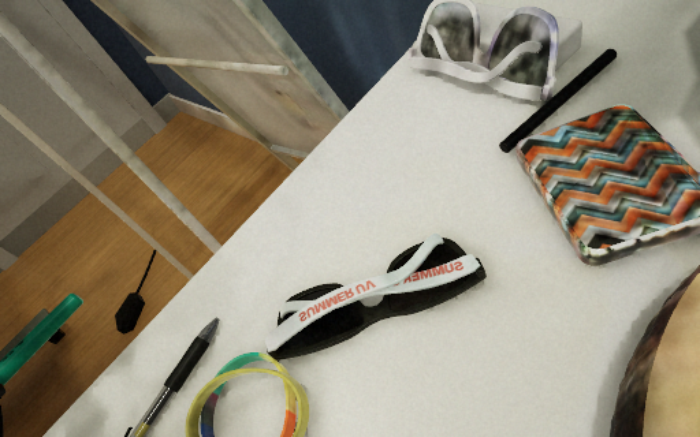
depth to the patterned case @ (x=656, y=201) (metres): 0.254
the black white eyewear @ (x=324, y=321) z-depth (metres): 0.294
point (x=561, y=327) vs the white sunglasses @ (x=536, y=30) nearer: point (x=561, y=327)
shallower of the black marker pen @ (x=522, y=134) and the green craft knife @ (x=49, y=327): green craft knife
depth reading for the yellow wristband @ (x=302, y=402) (metres): 0.252
